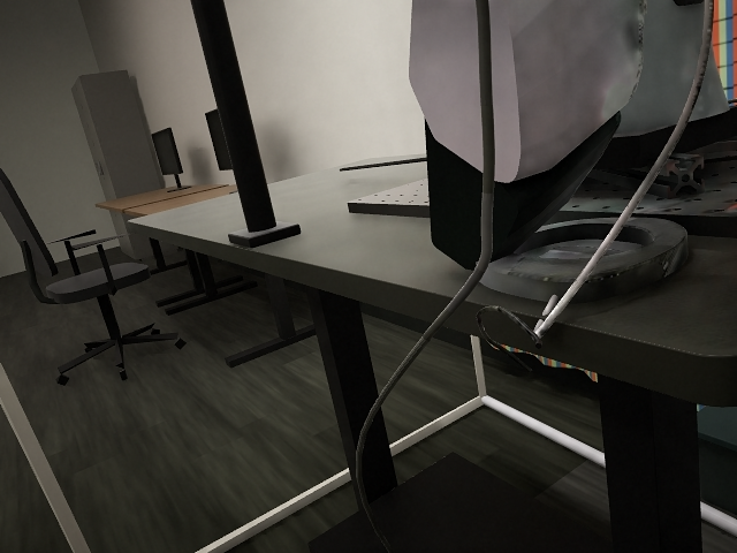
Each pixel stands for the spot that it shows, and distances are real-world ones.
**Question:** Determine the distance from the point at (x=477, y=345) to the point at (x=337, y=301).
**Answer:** About 85.7 cm

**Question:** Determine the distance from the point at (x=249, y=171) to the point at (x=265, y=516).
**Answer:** About 121.2 cm

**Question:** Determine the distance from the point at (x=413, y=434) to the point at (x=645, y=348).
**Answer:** About 160.6 cm

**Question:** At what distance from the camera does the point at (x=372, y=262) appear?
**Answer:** About 43.8 cm

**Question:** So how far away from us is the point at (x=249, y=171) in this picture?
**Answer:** About 59.0 cm

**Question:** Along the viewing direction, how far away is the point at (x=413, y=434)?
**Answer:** About 176.8 cm

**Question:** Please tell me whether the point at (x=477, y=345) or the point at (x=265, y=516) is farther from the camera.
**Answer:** The point at (x=477, y=345)

